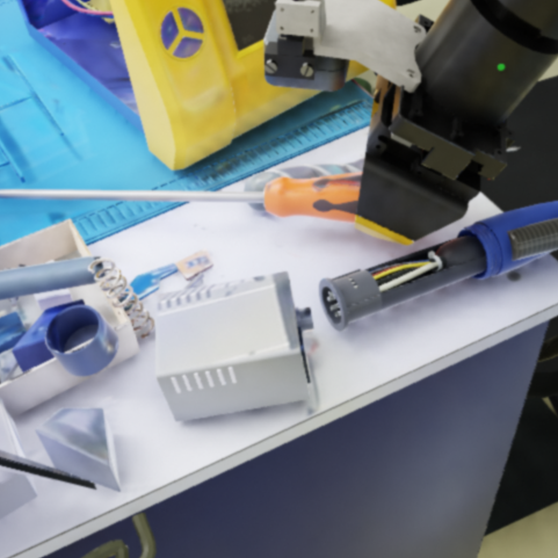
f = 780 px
range to the light grey metal box @ (211, 345): 37.3 cm
the blue black cable connector @ (414, 272) camera depth: 41.9 cm
est. distance the large orange screwdriver @ (277, 191) to the grey wedge @ (88, 440): 18.3 cm
the small flat tan block @ (193, 265) to the blue black cable connector @ (414, 272) dist: 13.5 cm
depth reading for the large orange screwdriver @ (277, 191): 45.9 cm
farther from viewpoint the small flat tan block @ (193, 265) vs the grey wedge @ (88, 440): the small flat tan block
distance camera to the surface at (223, 73): 49.0 cm
3D distance between the short hollow blue cylinder @ (65, 327) and the surface at (117, 159): 18.1 cm
